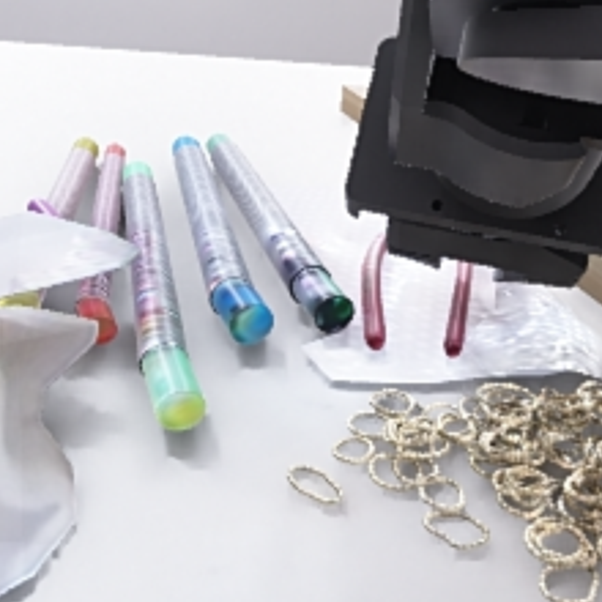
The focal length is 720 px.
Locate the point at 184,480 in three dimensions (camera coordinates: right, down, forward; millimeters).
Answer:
(-35, 55, 217)

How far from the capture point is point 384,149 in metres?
0.244

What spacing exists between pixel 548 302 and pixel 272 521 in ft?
0.607

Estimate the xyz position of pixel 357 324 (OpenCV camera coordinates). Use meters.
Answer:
(0.024, 0.011, 0.304)

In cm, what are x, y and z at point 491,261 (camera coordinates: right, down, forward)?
(6.7, -1.3, 25.3)

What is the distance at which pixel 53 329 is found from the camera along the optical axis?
0.245 meters

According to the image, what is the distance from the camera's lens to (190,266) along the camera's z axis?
343mm

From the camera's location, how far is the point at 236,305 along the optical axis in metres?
0.279

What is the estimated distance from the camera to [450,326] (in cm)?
29.4

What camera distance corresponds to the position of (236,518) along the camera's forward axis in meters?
0.205

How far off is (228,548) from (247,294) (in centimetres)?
11.3

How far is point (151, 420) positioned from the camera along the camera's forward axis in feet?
0.791

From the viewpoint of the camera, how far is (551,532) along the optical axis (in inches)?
8.01

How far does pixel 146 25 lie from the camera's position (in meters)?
1.875
